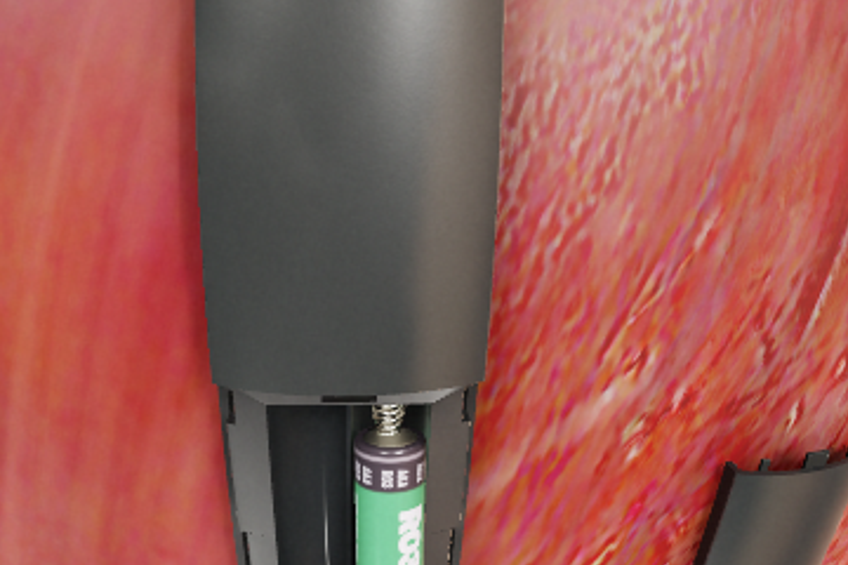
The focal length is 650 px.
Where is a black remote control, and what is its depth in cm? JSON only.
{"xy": [323, 147], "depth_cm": 7.2}
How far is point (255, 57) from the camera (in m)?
0.069
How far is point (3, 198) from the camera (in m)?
0.085
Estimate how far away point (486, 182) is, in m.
0.076
